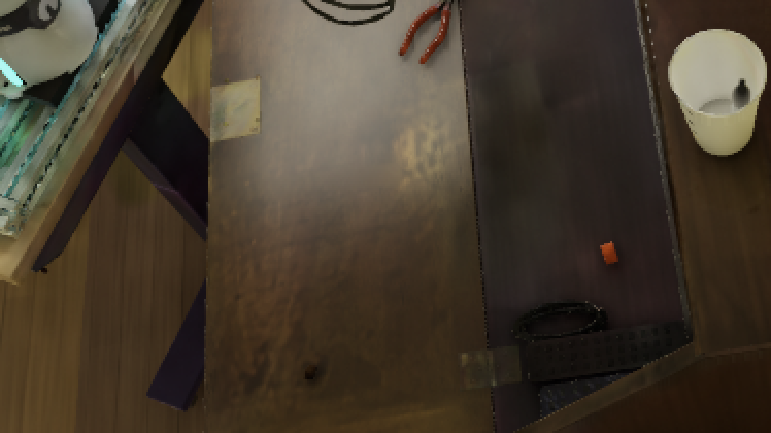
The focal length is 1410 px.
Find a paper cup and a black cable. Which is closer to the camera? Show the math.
Paper cup: at (704, 62), depth ≈ 132.5 cm
Black cable: at (576, 308), depth ≈ 155.3 cm
Depths: 132.5 < 155.3
Closer: paper cup
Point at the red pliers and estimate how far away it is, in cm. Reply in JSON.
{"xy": [436, 9], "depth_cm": 177.9}
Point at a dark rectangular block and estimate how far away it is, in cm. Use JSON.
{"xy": [549, 357], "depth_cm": 152.3}
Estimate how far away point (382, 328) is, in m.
1.596
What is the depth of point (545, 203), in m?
1.636
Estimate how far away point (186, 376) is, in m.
2.320
